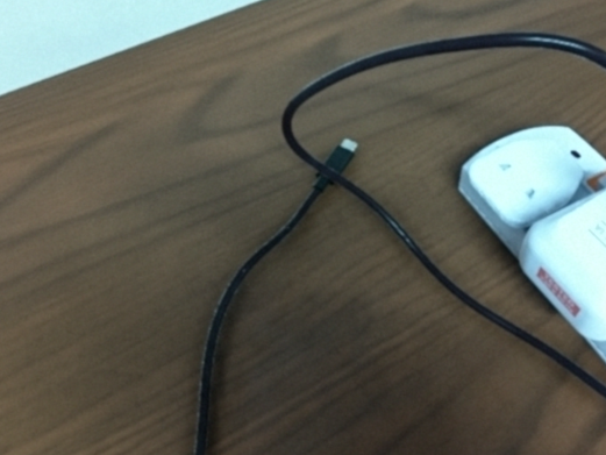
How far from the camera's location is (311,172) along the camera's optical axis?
30.8 cm

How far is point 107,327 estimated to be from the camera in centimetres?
27.8

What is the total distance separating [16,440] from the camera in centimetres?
25.7

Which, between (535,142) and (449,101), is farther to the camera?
(449,101)

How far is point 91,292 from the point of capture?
0.289m

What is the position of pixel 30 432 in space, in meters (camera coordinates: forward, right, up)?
(0.257, -0.113, -0.086)

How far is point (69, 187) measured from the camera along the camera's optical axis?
0.325 m

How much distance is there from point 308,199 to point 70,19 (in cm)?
19.2

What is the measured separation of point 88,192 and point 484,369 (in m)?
0.227

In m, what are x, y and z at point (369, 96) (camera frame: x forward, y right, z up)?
(0.333, 0.041, 0.080)

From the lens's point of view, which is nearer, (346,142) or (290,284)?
(290,284)

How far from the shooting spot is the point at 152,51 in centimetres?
37.7

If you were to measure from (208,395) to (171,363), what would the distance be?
0.101 ft

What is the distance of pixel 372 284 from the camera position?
0.269m

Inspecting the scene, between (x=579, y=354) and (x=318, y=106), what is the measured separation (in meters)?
0.196

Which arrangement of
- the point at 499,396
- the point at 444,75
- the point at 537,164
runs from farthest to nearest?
1. the point at 444,75
2. the point at 537,164
3. the point at 499,396

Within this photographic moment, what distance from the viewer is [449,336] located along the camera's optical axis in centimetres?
25.0
